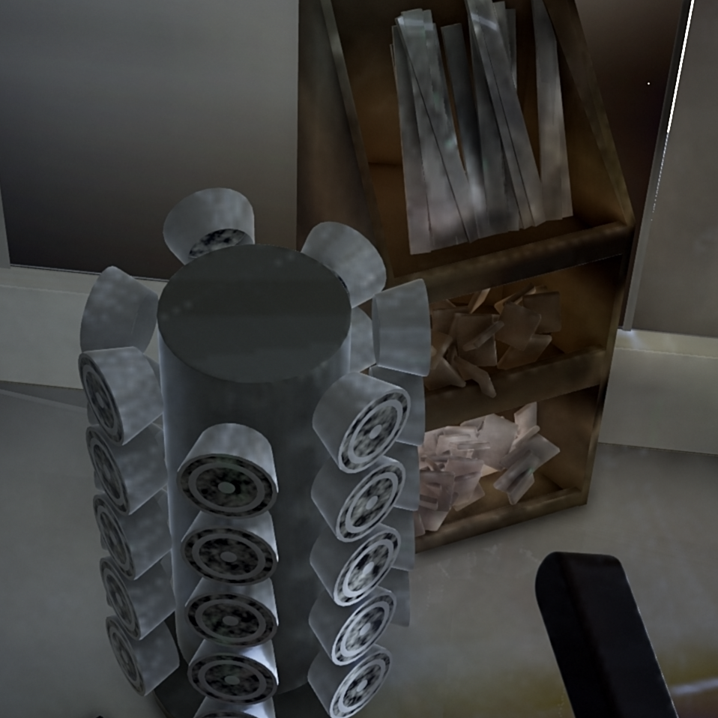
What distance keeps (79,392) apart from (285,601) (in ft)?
1.15

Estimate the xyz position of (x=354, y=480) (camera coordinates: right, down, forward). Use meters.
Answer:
(-0.002, 0.065, 1.101)

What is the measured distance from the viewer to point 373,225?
120.3cm

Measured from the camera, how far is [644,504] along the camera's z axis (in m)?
1.45

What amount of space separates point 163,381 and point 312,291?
95 millimetres

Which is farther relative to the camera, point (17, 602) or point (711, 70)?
point (17, 602)

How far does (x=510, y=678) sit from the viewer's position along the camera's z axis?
134.9cm

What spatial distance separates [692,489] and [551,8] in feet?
1.37

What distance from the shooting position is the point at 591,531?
1435 mm

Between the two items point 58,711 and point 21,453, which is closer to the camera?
point 58,711

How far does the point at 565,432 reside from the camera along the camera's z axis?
141.5 centimetres

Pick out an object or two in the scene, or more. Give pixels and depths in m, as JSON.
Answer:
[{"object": "pod carousel", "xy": [252, 354], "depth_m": 1.086}]

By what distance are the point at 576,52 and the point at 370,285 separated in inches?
7.42

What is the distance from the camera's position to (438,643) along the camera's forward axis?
1.37m

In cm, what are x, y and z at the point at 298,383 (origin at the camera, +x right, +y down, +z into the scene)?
(-3.2, 1.3, 108.2)

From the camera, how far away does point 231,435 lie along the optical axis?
3.499ft

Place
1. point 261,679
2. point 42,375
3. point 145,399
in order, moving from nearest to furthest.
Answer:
point 145,399 < point 261,679 < point 42,375

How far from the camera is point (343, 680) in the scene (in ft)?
4.04
